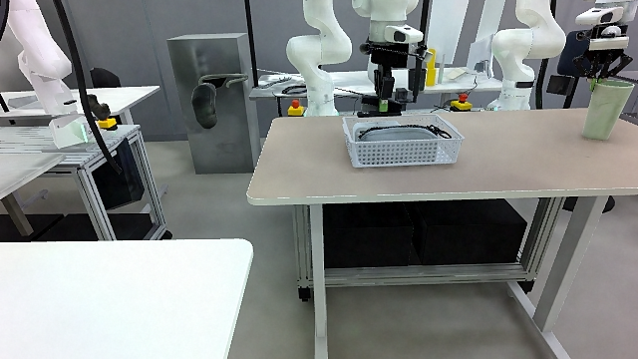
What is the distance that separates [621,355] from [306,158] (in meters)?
1.501

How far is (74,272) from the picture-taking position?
576 mm

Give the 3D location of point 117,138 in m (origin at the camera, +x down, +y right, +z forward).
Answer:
(-0.194, -0.944, 1.592)

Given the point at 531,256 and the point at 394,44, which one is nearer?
the point at 394,44

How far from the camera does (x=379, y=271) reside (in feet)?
5.138

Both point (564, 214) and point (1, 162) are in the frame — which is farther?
point (564, 214)

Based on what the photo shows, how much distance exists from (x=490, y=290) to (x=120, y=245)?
164.3cm

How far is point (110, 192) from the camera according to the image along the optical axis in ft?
5.518

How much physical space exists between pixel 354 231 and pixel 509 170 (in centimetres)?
75.9

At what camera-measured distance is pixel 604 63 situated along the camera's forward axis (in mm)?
938

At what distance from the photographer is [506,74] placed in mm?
1380

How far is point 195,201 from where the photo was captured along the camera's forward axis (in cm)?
249.1

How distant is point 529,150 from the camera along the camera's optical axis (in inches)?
37.72

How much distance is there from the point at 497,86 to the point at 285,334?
1.644m

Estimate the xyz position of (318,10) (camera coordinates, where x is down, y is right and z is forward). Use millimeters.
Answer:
(-613, -2, 1234)

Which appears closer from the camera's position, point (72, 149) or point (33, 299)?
point (33, 299)

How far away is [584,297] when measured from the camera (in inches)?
63.34
